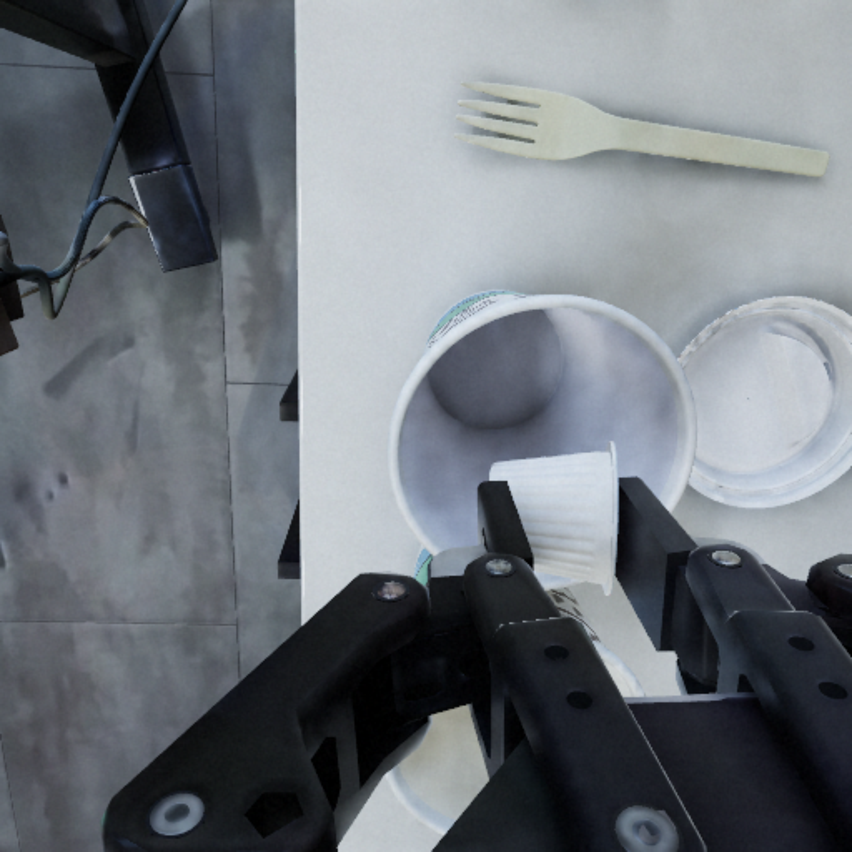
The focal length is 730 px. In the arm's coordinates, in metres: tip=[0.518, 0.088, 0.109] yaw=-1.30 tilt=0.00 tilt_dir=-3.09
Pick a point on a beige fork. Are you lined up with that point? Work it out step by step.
Beige fork: at (576, 122)
Where the gripper would land: (541, 489)
Error right in the picture ≈ 0.035 m
Error up in the picture ≈ 0.096 m
Picture right, in the arm's axes = (cos(yaw), sin(yaw)) = (cos(-1.30), sin(-1.30)) = (0.267, -0.964)
Picture up, in the arm's axes = (-sin(yaw), cos(yaw)) = (0.964, 0.267)
Move = error right × picture right + error up × picture up = 0.035 × (0.267, -0.964) + 0.096 × (0.964, 0.267) = (0.102, -0.008) m
Goal = tip + move = (0.518, 0.088) + (0.102, -0.008) = (0.620, 0.080) m
Distance to move = √(0.102² + (-0.008)²) = 0.102 m
Lined up (within 0.02 m)? 0.102 ≥ 0.02, so no
